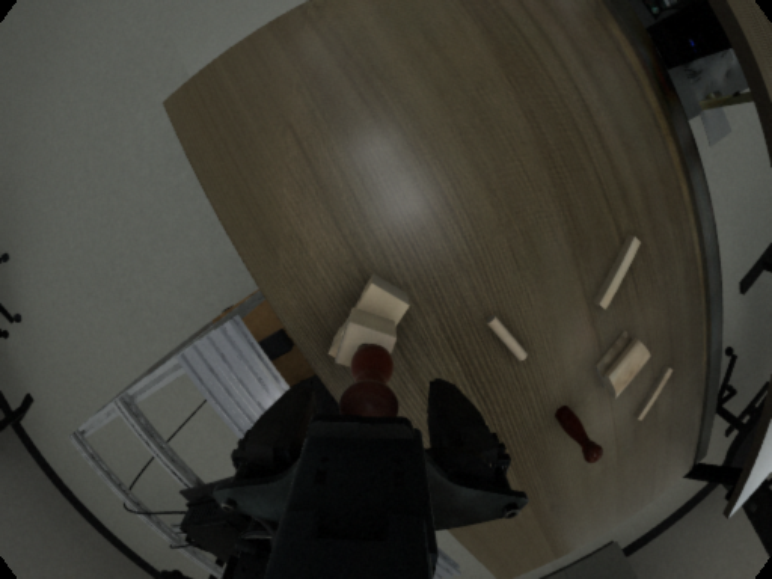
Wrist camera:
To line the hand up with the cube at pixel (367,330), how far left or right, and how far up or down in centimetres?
Left: 0.5 cm and up: 1.6 cm
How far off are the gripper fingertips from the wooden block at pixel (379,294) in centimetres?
8.1 cm
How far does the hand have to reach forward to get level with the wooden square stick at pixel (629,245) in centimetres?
9.9 cm
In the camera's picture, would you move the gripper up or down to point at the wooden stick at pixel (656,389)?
Down
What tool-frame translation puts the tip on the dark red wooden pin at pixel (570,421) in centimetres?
Right: 17.5 cm, down: 9.4 cm and forward: 7.9 cm
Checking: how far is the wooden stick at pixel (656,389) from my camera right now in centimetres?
26.0 cm
